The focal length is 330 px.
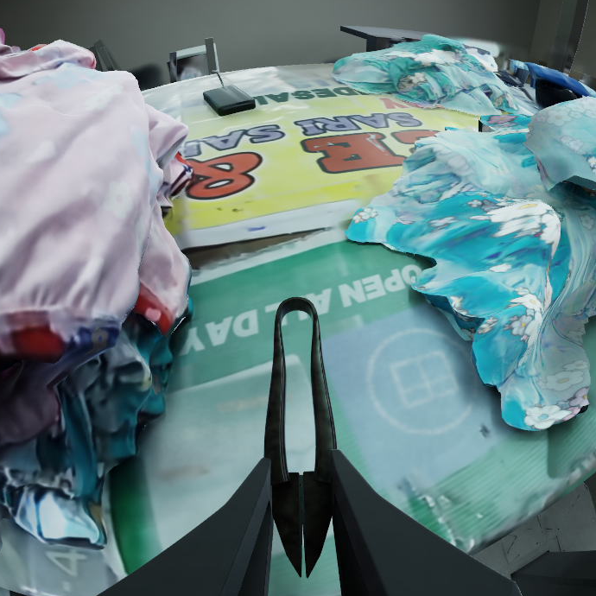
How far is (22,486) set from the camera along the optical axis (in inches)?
4.70

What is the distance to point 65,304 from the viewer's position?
0.276 ft

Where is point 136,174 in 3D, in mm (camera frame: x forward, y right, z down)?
(121, -67, -52)

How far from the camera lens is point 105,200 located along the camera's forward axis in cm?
10.6

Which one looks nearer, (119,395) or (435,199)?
(119,395)

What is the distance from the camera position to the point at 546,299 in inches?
7.15

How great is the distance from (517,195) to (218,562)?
0.297 m

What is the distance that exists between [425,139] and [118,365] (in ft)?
0.973

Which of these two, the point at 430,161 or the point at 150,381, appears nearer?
the point at 150,381

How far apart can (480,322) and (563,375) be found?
7.9 cm

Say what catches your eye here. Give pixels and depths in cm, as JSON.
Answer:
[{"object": "pale pink garment", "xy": [14, 54], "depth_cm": 14.2}]

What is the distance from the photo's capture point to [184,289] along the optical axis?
208 mm

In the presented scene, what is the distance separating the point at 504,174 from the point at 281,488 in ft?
0.942

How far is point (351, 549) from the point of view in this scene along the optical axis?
74 millimetres

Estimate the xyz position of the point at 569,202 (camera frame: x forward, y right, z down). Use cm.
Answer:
(20.5, 22.7, -8.2)

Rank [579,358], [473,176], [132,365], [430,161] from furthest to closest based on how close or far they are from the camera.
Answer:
[430,161], [473,176], [579,358], [132,365]

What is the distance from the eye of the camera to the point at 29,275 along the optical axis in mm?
74

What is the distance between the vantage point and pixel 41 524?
0.413 feet
